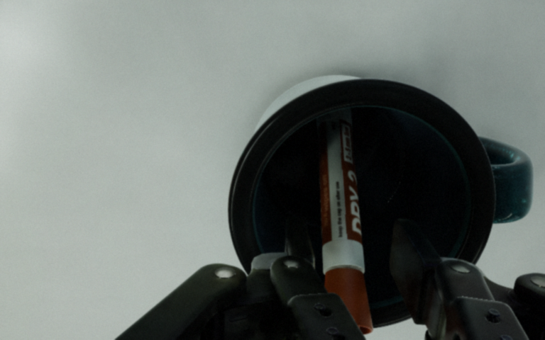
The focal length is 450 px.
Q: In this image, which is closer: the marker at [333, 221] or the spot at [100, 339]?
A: the marker at [333, 221]
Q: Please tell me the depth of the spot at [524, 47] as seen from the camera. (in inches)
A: 9.6 in
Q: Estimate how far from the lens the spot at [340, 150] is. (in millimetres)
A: 207 mm
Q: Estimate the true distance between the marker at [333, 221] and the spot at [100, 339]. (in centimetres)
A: 19.8 cm
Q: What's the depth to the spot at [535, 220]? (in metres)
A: 0.272 m
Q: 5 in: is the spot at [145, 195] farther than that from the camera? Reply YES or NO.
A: YES
